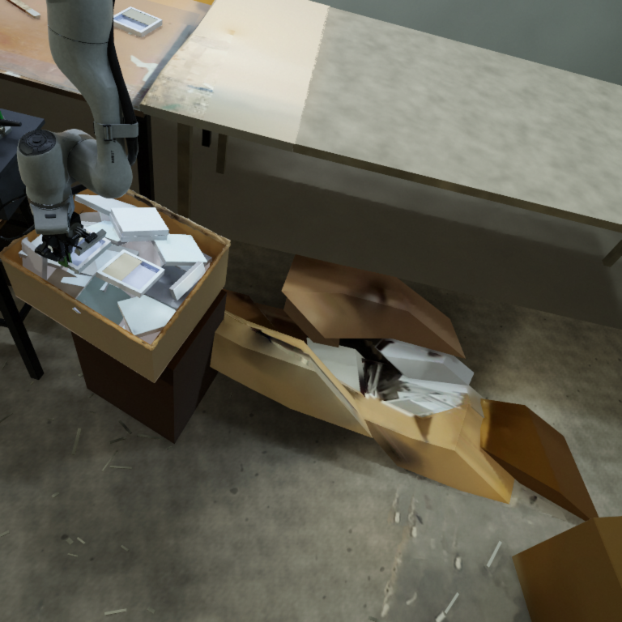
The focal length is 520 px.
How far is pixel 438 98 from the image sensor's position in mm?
1760

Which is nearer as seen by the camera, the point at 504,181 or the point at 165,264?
the point at 165,264

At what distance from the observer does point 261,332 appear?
1.675m

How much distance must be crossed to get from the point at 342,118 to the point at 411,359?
84.8 centimetres

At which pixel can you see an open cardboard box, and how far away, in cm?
(457, 462), 178.6 cm

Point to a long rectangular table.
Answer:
(249, 69)

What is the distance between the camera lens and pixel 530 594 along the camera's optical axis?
164.5cm

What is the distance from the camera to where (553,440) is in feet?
6.537

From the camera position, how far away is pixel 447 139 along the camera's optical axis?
1.613 metres

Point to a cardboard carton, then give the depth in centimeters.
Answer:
(328, 307), 177.5 centimeters

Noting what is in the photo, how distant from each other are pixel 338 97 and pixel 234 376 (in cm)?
96.1

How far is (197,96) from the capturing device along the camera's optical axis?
1.486 metres

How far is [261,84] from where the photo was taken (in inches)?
62.68

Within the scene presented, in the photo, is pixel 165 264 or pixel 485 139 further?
pixel 485 139

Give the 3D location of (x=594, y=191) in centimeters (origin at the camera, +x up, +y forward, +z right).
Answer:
(36.8, 160.1, 87.1)

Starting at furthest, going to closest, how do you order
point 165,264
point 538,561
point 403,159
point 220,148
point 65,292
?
point 220,148, point 538,561, point 403,159, point 165,264, point 65,292

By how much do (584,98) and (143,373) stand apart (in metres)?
1.882

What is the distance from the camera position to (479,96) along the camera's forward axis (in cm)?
182.5

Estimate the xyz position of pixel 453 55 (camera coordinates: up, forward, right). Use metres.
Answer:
(0.975, 1.985, 0.543)

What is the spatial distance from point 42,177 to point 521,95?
164.1 cm
